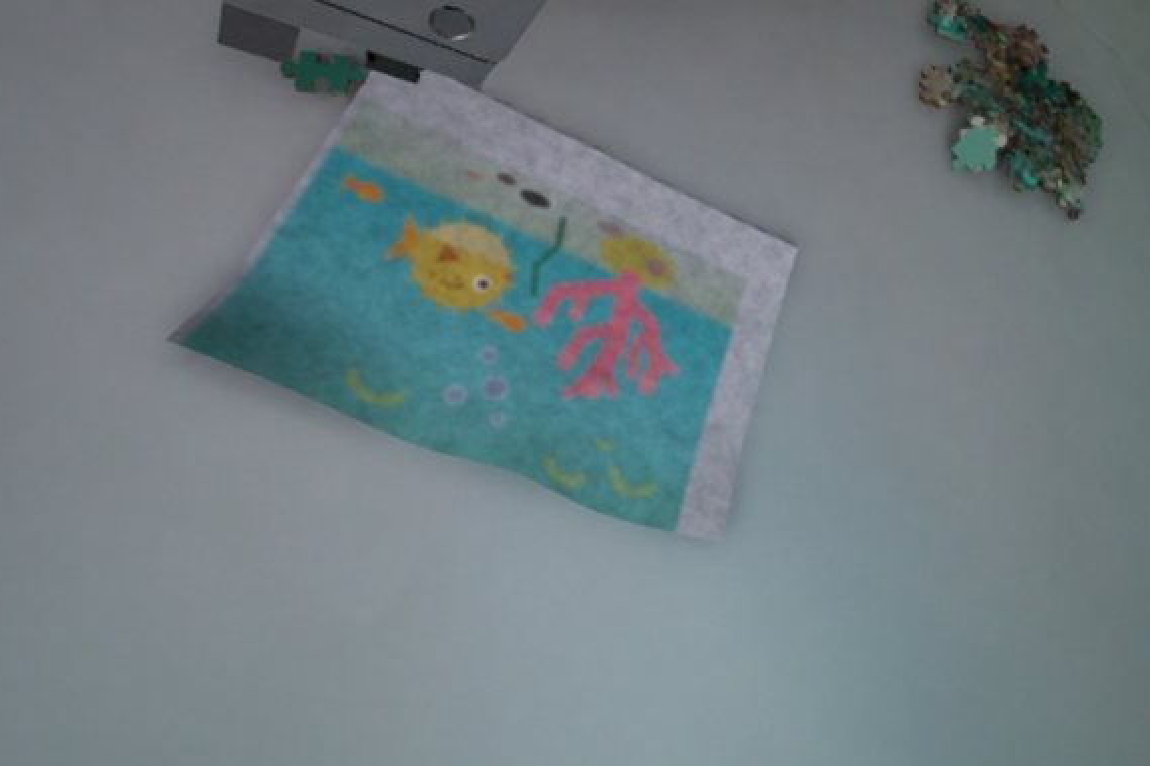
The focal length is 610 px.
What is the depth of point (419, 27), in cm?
7.6
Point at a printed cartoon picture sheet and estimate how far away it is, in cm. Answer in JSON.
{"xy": [535, 300], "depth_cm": 17.5}
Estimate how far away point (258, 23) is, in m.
0.143
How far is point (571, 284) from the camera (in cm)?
18.0
